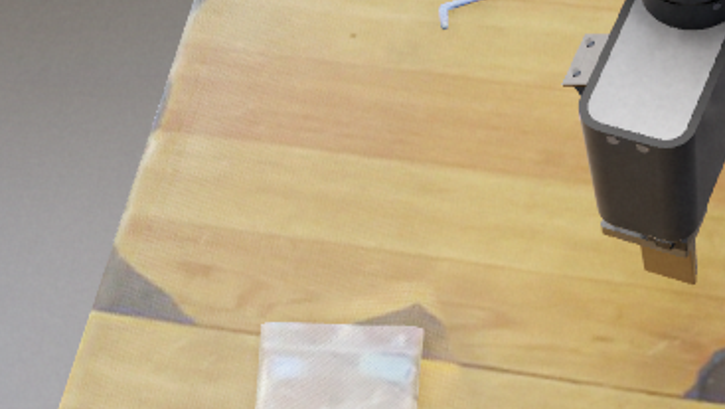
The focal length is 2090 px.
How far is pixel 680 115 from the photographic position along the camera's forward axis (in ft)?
2.538

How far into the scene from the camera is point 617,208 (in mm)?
823

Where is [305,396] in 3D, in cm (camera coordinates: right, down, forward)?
(-2.6, 8.7, 94.9)

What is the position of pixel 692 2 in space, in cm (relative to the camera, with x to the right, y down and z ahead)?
(12.2, -7.5, 77.3)

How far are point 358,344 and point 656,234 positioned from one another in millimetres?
186

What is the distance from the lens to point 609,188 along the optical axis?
31.94 inches

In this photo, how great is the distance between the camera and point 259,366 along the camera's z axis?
962 mm

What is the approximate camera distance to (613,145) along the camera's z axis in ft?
2.561

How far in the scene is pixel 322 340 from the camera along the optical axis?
964 millimetres

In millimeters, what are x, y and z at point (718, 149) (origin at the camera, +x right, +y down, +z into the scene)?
(140, -22, 821)

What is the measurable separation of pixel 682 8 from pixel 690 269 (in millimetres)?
152

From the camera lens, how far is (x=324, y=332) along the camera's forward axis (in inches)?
38.04

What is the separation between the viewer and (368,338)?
0.962 meters

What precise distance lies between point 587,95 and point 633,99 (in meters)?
0.017

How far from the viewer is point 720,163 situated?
2.735ft
